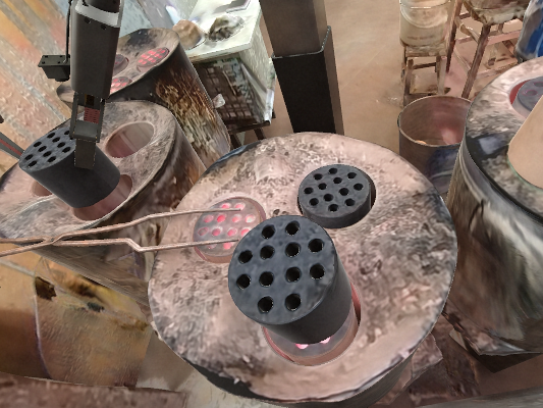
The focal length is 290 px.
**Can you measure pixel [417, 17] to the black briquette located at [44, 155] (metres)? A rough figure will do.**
1.59 meters.

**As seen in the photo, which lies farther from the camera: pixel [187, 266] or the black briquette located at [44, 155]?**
The black briquette located at [44, 155].

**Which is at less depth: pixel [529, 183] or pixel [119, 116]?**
Pixel [529, 183].

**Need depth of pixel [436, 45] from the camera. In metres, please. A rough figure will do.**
1.40 meters.

